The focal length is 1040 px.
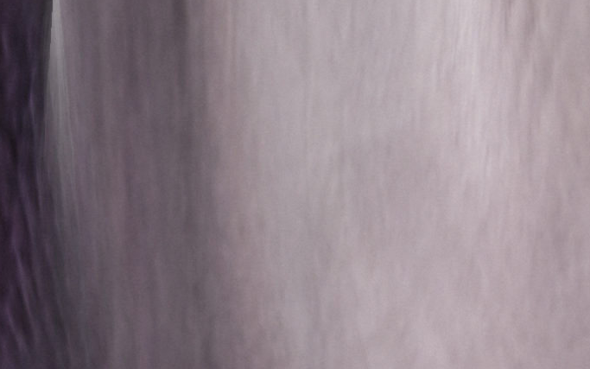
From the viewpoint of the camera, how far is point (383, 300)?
0.141ft

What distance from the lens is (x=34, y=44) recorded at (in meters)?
0.046

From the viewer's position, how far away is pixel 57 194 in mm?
44

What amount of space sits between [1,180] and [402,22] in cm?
2.0

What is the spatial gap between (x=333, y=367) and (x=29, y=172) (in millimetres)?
16

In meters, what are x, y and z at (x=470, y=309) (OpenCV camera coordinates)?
(0.008, 0.006, 0.047)

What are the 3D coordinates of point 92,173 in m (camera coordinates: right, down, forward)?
(-0.008, 0.000, 0.039)

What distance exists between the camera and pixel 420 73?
0.135ft

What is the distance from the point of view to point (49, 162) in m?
0.044

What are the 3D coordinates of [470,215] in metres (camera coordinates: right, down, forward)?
(0.008, 0.001, 0.046)

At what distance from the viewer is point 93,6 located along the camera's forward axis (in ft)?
0.115

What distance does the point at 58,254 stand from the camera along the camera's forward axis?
0.146 ft

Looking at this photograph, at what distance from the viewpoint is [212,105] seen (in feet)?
0.112

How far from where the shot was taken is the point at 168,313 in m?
0.038

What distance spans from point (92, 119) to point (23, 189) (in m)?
0.011
